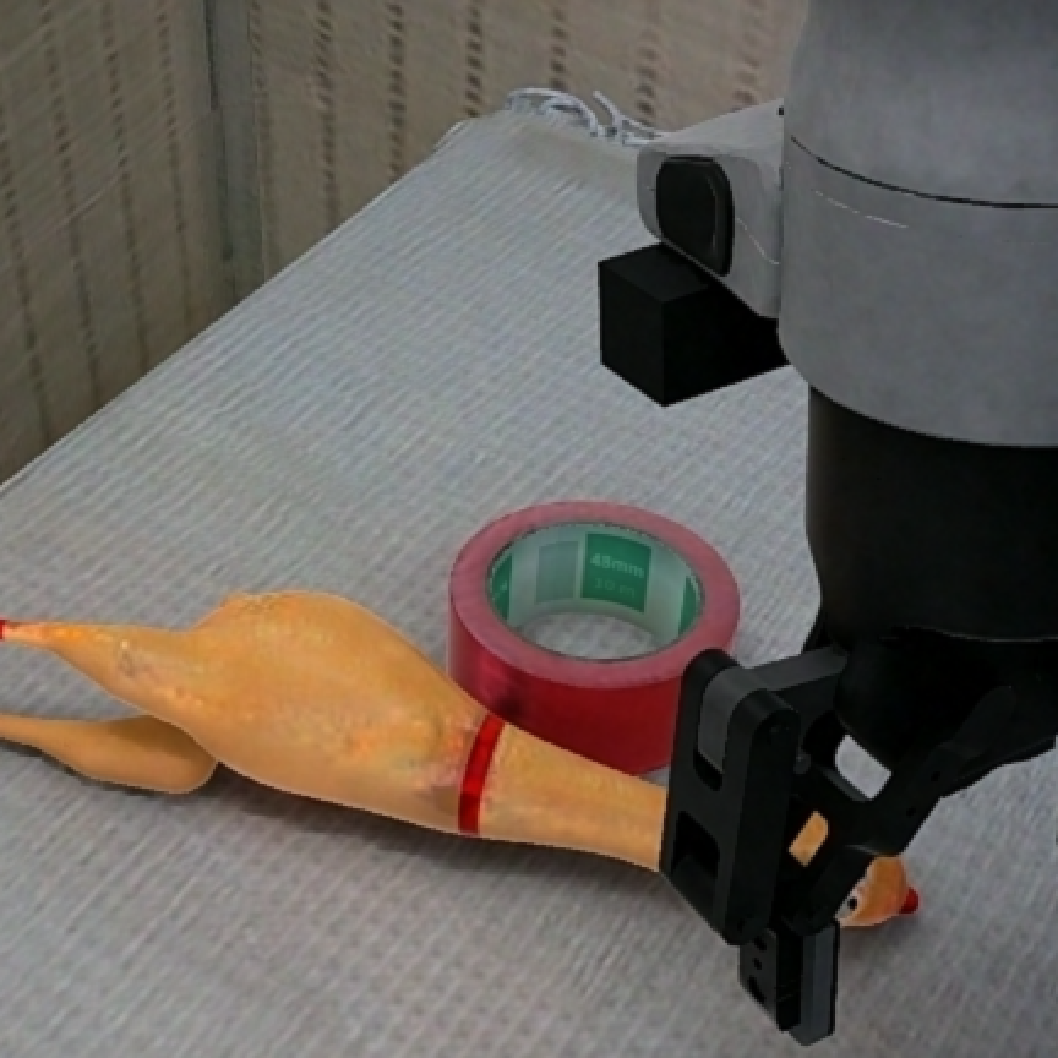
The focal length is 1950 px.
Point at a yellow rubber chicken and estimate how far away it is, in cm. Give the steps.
Position in the image: (317, 701)
Edge pixels: (277, 788), (309, 592)
Apparent span = √((309 - 277)² + (788 - 592)²) = 199 px
True span ≈ 6.5 cm
Distance = focal length × true span / apparent span = 1950 × 6.5 / 199 = 63.7 cm
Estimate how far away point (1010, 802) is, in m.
0.675
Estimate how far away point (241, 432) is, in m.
0.835
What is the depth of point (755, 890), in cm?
40.3
